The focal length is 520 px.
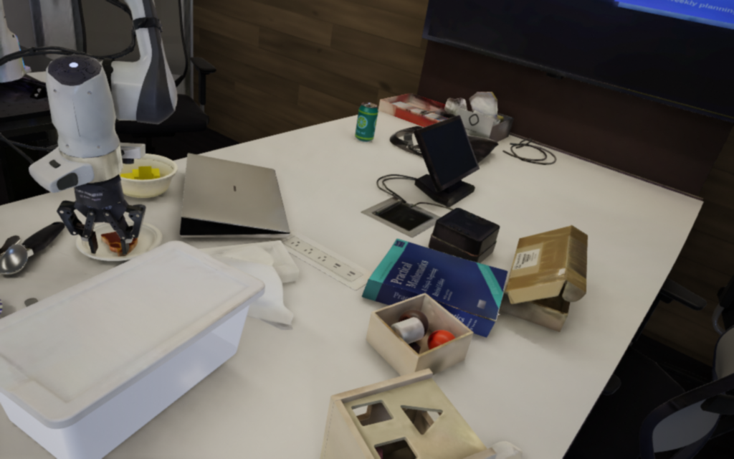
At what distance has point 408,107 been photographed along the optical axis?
2.171 meters

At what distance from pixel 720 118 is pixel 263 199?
1443 mm

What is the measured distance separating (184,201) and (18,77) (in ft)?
1.581

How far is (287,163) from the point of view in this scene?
4.956 feet

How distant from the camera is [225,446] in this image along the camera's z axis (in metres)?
0.674

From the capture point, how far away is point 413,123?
2.055 metres

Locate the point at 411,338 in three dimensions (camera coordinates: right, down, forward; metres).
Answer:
(0.070, 0.172, 0.829)

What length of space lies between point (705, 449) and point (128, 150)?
6.692 feet

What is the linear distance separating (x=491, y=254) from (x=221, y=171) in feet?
2.254

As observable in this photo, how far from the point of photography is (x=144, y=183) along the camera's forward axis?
3.805ft

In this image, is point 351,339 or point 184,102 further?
point 184,102

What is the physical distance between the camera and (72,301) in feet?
2.264

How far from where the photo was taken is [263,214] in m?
1.163

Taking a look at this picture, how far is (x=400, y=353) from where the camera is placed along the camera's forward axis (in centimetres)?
82.4

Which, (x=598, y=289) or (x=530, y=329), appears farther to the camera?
(x=598, y=289)

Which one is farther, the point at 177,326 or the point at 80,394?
the point at 177,326

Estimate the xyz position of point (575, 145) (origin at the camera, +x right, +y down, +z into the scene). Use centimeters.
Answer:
(80.0, -32.0, 199.9)
